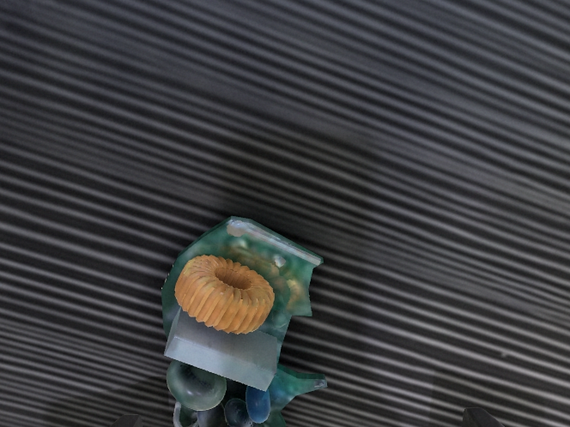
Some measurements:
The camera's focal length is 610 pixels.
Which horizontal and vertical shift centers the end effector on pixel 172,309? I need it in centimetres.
2.4 to the left, 1.6 up
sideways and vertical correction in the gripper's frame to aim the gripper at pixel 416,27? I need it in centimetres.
1.9 to the right, 6.6 up
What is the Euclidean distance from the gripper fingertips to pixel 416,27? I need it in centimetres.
7.2
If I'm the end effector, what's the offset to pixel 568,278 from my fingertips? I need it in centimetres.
5.1 to the right, 1.8 up, 2.0 forward
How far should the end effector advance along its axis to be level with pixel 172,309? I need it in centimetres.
1.5
